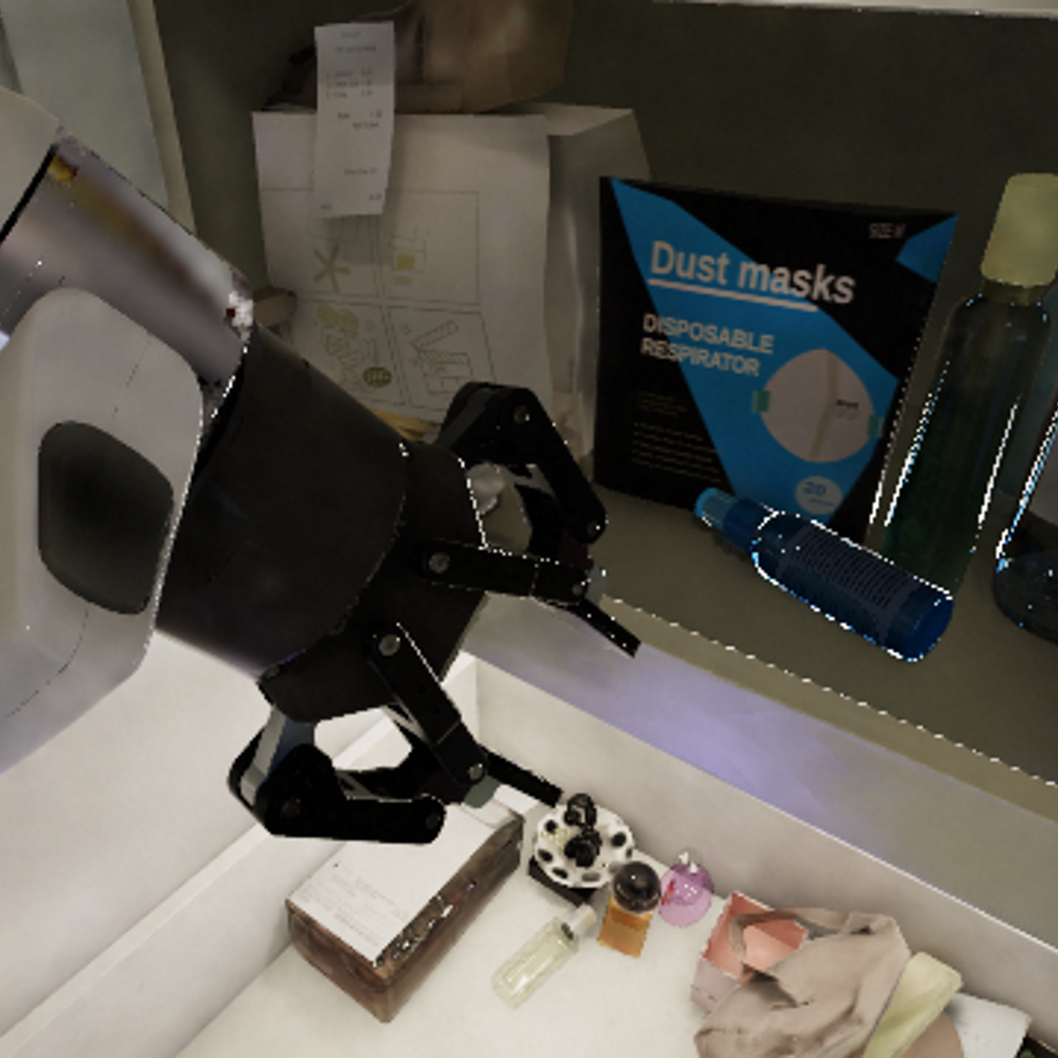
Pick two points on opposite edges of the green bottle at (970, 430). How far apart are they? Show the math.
True size ≈ 3.7 cm
Endpoints: (920, 412), (1010, 445)
Apparent size = √((1010 - 920)² + (445 - 412)²) = 96 px
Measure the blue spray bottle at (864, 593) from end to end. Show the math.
True size ≈ 8.7 cm
Endpoints: (752, 535), (942, 634)
Apparent size = √((942 - 752)² + (634 - 535)²) = 214 px
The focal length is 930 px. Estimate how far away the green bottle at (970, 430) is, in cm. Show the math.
Distance = focal length × true size / apparent size = 930 × 3.7 / 96 = 35.8 cm
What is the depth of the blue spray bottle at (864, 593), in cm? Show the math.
Distance = focal length × true size / apparent size = 930 × 8.7 / 214 = 37.8 cm
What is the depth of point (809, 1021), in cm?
63.6
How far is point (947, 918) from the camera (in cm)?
73.7
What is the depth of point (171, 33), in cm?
47.1
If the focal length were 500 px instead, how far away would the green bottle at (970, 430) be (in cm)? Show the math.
Distance = focal length × true size / apparent size = 500 × 3.7 / 96 = 19.3 cm
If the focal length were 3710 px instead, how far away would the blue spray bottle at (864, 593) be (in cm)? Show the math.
Distance = focal length × true size / apparent size = 3710 × 8.7 / 214 = 150.8 cm
